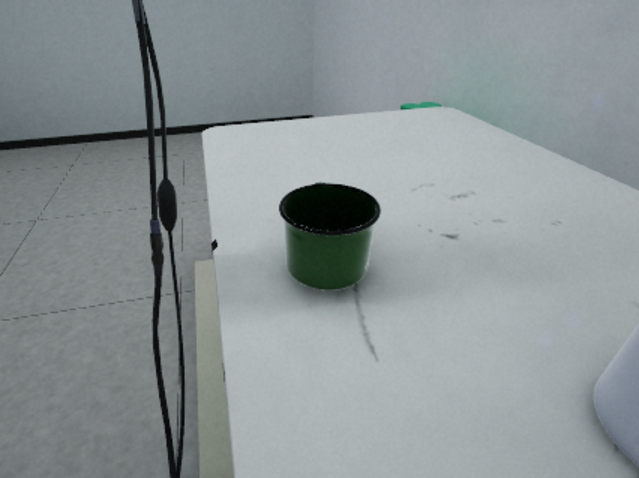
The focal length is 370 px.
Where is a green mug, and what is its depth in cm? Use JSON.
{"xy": [335, 240], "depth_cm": 32.9}
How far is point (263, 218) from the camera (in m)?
0.488
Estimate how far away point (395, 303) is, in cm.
35.2
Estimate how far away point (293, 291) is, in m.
0.369
